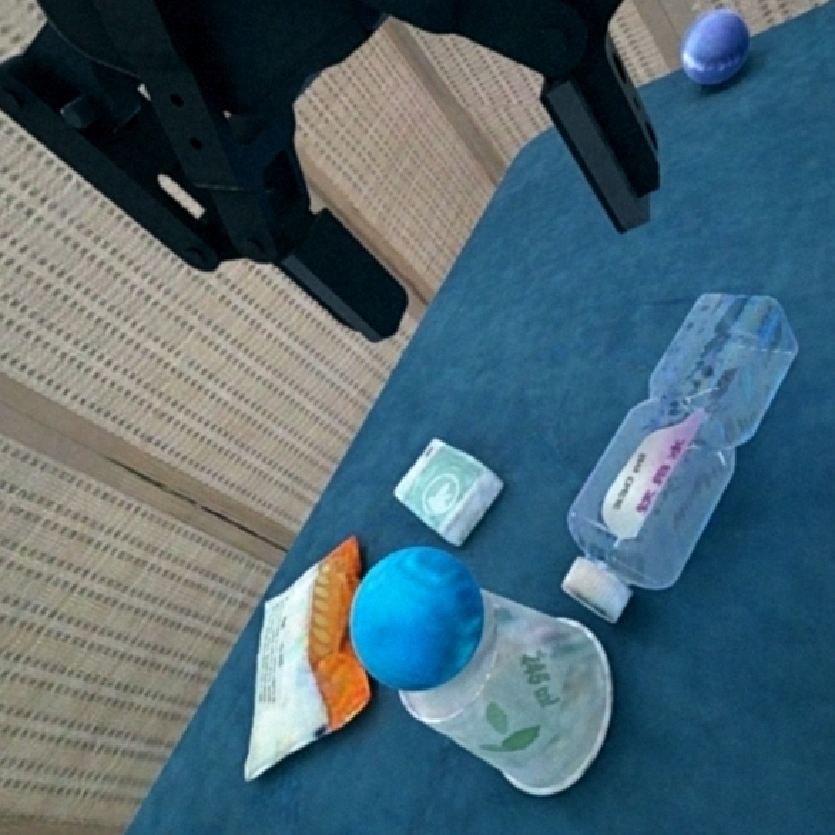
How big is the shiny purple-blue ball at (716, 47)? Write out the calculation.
Real size: about 6.1 cm
Edges: (681, 47), (749, 47)
Size in pixels = 749 - 681 = 68 px
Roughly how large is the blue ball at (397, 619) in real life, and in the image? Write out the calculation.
Real size: about 4.9 cm
Edges: (350, 619), (484, 619)
Size in pixels = 484 - 350 = 134 px
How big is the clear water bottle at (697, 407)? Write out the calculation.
Real size: about 16.0 cm
Edges: (608, 572), (759, 295)
Size in pixels = sqrt((759 - 608)^2 + (572 - 295)^2) = 315 px
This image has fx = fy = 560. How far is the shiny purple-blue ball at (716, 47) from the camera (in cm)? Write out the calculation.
Distance from the camera = focal length * real size / size in pixels = 560 * 6.1 / 68 = 50.2 cm
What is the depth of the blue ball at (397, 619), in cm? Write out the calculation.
Distance from the camera = focal length * real size / size in pixels = 560 * 4.9 / 134 = 20.5 cm
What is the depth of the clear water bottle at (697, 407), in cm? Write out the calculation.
Distance from the camera = focal length * real size / size in pixels = 560 * 16.0 / 315 = 28.4 cm
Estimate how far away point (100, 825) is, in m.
0.85
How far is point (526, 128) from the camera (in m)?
1.23
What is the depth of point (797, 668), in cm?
22.2
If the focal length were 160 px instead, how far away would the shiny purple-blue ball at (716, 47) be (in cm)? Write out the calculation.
Distance from the camera = focal length * real size / size in pixels = 160 * 6.1 / 68 = 14.4 cm
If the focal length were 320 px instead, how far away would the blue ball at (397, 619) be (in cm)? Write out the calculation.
Distance from the camera = focal length * real size / size in pixels = 320 * 4.9 / 134 = 11.7 cm
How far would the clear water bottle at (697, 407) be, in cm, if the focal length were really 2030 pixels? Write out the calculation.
Distance from the camera = focal length * real size / size in pixels = 2030 * 16.0 / 315 = 103.1 cm
